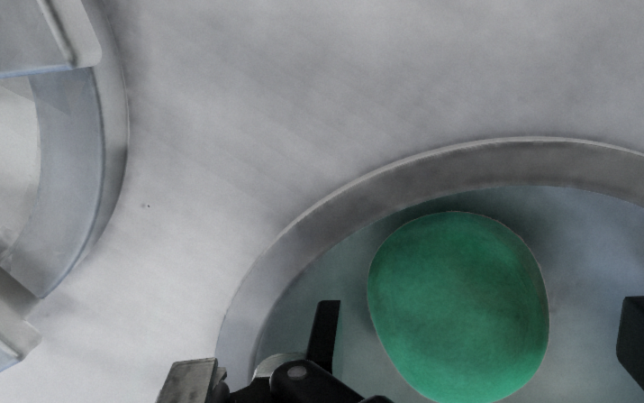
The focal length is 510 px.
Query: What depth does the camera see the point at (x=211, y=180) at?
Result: 12.4 centimetres
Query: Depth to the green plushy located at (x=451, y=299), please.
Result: 14.6 centimetres
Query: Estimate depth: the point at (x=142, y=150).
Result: 12.2 centimetres
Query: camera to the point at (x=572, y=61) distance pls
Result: 10.7 centimetres
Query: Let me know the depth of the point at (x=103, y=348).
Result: 15.0 centimetres
